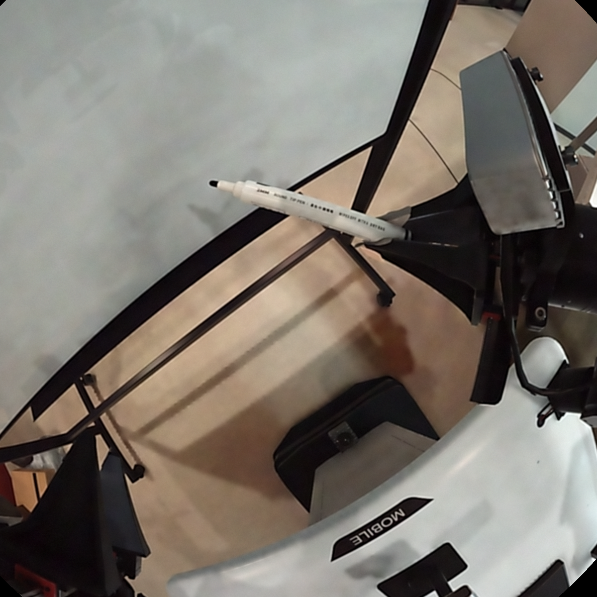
Is the whiteboard pen located at (271,196) at less than 200 millimetres from the camera? Return a boolean.

True

Estimate the distance between the camera and the spot at (427,571).

204 millimetres.

I'm wondering how far the spot at (378,406) is from the whiteboard pen located at (271,196).

831 millimetres.

What's the camera's distance to the spot at (332,207)?

161 millimetres.

distance from the spot at (430,160) to the spot at (427,571)?

1468 millimetres.

What's the distance to the spot at (83,518) from the camera position?

76 millimetres.

The spot at (364,171) is how far from the camera?

571 millimetres.

Could you estimate how far the spot at (430,160) is from the camera?

1150 millimetres.

